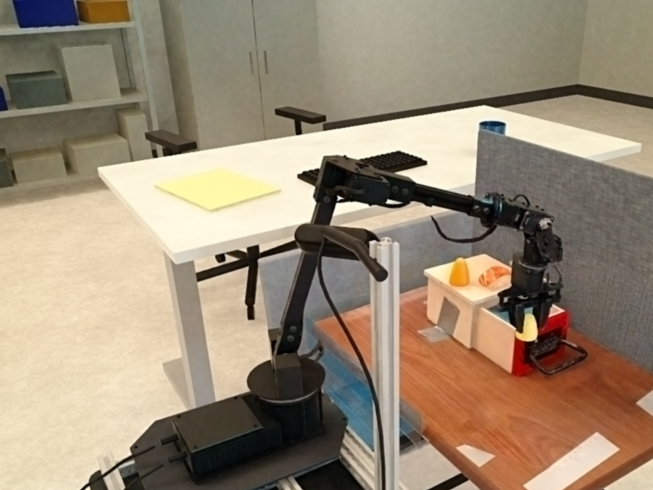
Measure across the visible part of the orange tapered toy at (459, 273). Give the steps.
Actual span: about 4.9 cm
Endpoints: (459, 258), (459, 286)
Span in pixels = 286 - 258 = 28 px
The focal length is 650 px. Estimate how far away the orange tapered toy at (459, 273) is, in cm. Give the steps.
Depth = focal length * actual span / span in pixels = 650 * 4.9 / 28 = 113.8 cm
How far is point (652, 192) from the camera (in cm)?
97.7
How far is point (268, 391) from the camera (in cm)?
84.4
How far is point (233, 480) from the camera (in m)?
0.81
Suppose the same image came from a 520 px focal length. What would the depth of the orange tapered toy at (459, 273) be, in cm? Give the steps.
Depth = focal length * actual span / span in pixels = 520 * 4.9 / 28 = 91.0 cm
